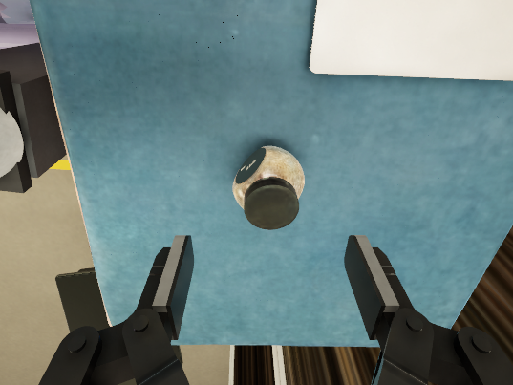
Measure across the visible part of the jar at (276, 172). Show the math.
Physical span: about 9.3 cm
Endpoints: (233, 181), (301, 168)
Apparent span = sqrt((301 - 233)^2 + (181 - 168)^2) = 69 px
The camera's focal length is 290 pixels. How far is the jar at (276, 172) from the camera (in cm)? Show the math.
Distance from the camera = focal length * physical span / apparent span = 290 * 9.3 / 69 = 39.1 cm
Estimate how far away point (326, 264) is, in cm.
51.6
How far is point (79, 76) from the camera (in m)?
0.360
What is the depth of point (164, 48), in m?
0.348
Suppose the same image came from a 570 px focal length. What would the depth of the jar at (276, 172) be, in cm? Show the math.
Distance from the camera = focal length * physical span / apparent span = 570 * 9.3 / 69 = 76.8 cm
